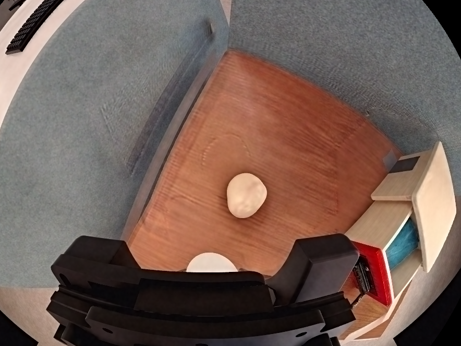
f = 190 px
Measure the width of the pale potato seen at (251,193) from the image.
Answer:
4.7 cm
